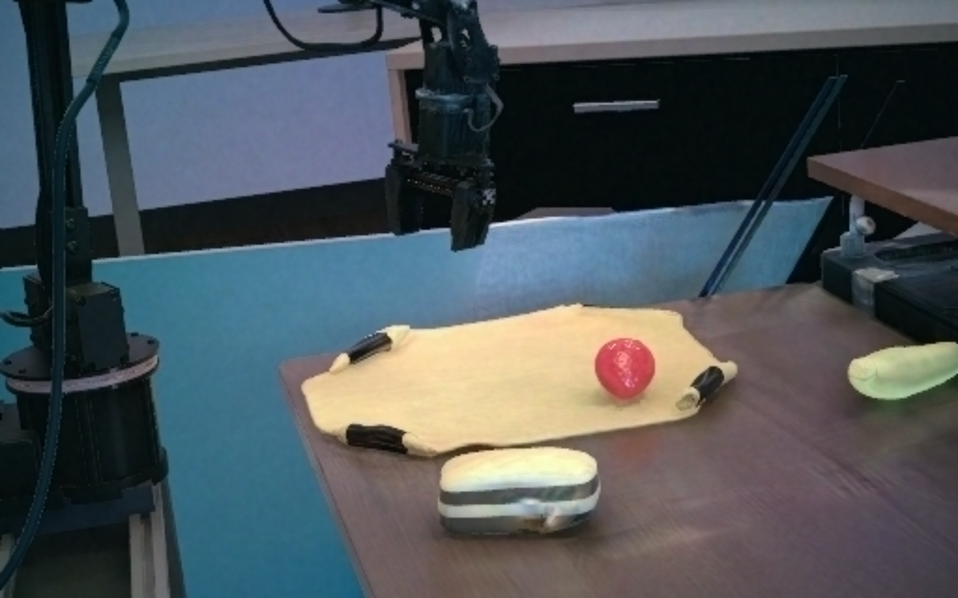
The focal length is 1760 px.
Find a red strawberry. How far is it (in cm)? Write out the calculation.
Position in the image: (622, 367)
Edge pixels: (604, 345), (647, 388)
Apparent size = √((647 - 604)² + (388 - 345)²) = 61 px
Physical size ≈ 4.1 cm
Depth = focal length × physical size / apparent size = 1760 × 4.1 / 61 = 118.3 cm
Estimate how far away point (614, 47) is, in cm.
248.0
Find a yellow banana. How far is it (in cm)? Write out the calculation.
Position in the image: (899, 365)
Edge pixels: (901, 347), (906, 395)
Apparent size = √((906 - 901)² + (395 - 347)²) = 48 px
Physical size ≈ 3.2 cm
Depth = focal length × physical size / apparent size = 1760 × 3.2 / 48 = 117.3 cm
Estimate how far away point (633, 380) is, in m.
1.186
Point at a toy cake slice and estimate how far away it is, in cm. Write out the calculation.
Position in the image: (524, 494)
Edge pixels: (439, 490), (600, 490)
Apparent size = 600 - 439 = 161 px
Physical size ≈ 9.1 cm
Depth = focal length × physical size / apparent size = 1760 × 9.1 / 161 = 99.5 cm
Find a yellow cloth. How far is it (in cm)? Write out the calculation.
Position in the image: (508, 361)
Edge pixels: (307, 404), (712, 355)
Apparent size = √((712 - 307)² + (404 - 355)²) = 408 px
Physical size ≈ 29.7 cm
Depth = focal length × physical size / apparent size = 1760 × 29.7 / 408 = 128.1 cm
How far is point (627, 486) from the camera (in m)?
1.055
